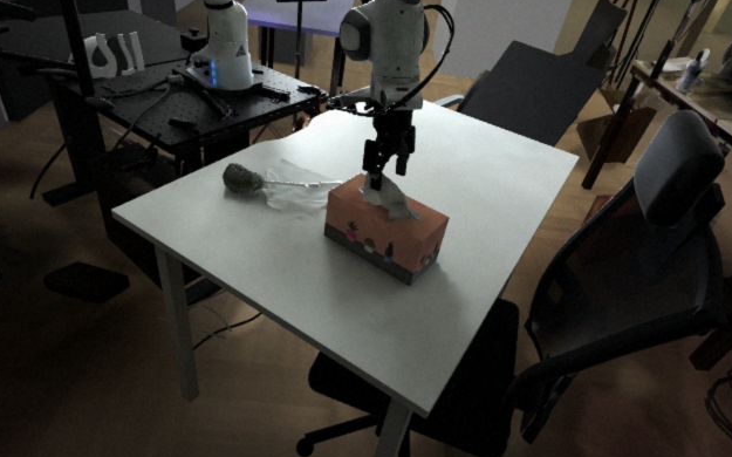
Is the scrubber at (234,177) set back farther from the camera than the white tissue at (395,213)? yes
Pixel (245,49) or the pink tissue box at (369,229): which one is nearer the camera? the pink tissue box at (369,229)
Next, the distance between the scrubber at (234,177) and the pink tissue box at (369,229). around 37.9 cm
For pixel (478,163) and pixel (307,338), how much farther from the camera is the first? around 61.5 cm
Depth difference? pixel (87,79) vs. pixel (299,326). around 49.2 cm
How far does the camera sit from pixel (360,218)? around 95.6 cm
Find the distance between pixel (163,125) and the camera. around 127.7 cm
